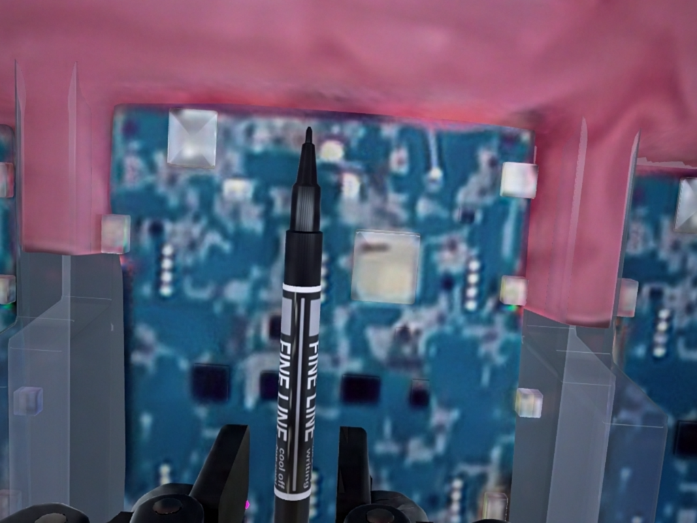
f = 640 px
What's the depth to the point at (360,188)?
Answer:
Roughly 167 millimeters.
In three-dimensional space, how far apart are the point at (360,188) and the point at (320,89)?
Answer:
Roughly 27 millimeters.
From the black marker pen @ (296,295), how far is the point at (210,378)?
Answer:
Roughly 35 millimeters.
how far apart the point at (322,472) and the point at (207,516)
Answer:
Roughly 60 millimeters.
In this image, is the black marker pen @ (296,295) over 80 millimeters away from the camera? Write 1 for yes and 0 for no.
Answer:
1
